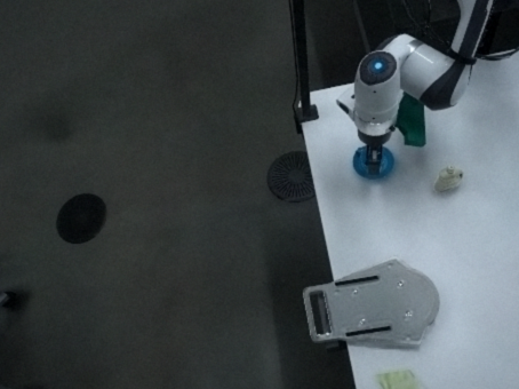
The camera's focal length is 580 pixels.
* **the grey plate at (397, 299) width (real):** 17 cm
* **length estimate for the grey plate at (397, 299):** 28 cm
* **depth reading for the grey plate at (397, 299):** 124 cm
